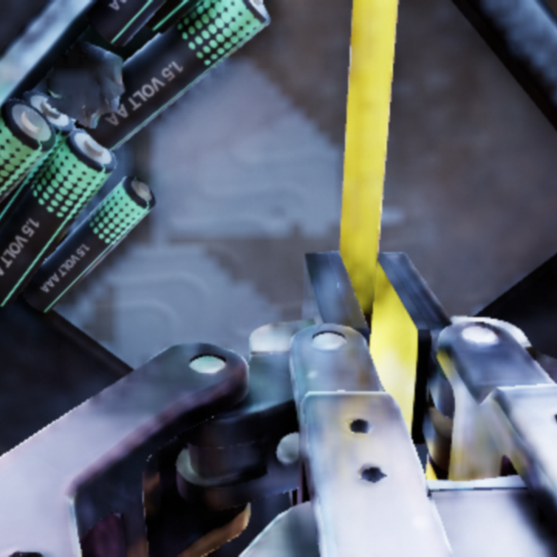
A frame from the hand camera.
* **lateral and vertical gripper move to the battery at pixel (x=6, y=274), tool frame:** left: 82 mm / down: 14 mm
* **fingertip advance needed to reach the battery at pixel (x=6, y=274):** 52 mm
